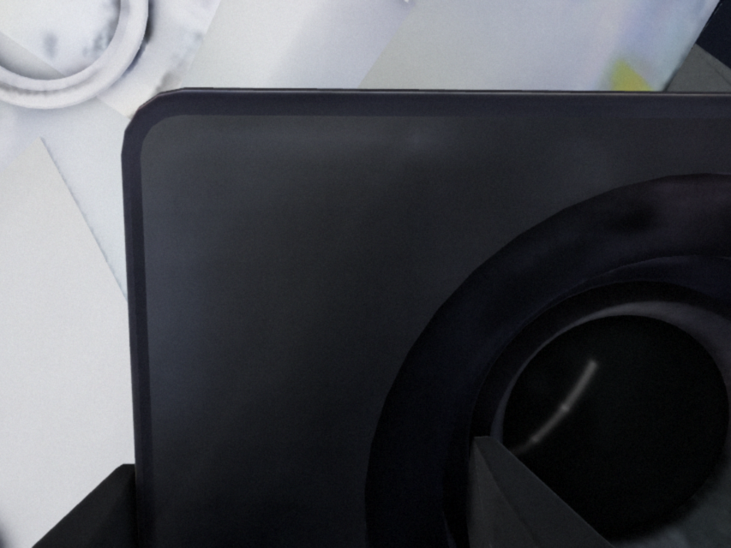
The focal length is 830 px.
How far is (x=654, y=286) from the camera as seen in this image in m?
0.12

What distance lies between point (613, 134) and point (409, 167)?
2.5 centimetres

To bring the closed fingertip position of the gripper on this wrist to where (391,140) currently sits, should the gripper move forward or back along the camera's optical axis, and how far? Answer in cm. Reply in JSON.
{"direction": "back", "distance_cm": 1.9}

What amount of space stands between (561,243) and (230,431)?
0.156 feet

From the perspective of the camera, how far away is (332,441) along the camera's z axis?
0.10 metres

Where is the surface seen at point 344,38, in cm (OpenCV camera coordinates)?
(-0.9, -9.9, 34.8)

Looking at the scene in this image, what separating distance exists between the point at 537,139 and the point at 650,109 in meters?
0.01

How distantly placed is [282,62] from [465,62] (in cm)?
7.8

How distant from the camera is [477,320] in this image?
106 mm

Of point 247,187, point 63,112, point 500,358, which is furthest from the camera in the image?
point 63,112

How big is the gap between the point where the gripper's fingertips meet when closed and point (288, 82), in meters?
0.26

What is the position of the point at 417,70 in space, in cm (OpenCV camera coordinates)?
(2.2, -8.7, 35.4)

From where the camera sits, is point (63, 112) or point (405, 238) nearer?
point (405, 238)

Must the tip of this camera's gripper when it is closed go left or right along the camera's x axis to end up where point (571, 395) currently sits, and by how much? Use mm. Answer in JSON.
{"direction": "right", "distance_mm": 40}

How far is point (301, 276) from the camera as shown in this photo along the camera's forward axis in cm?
9.9

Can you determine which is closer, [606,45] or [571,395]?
[571,395]

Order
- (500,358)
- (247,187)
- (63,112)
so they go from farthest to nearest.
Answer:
(63,112), (500,358), (247,187)

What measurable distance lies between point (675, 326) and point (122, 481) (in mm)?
85

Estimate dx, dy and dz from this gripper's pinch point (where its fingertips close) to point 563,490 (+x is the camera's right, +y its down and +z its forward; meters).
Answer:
(0.039, 0.005, 0.016)

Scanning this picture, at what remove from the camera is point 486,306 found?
0.11 metres

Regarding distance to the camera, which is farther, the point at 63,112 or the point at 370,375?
the point at 63,112

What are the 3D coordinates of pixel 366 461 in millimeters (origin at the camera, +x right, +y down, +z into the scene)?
(0, 24, 104)

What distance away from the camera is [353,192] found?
97 millimetres

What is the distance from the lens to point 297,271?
0.324 ft

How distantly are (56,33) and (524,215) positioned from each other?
290 mm

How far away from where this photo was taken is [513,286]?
10.6 centimetres

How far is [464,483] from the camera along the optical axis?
0.12 m
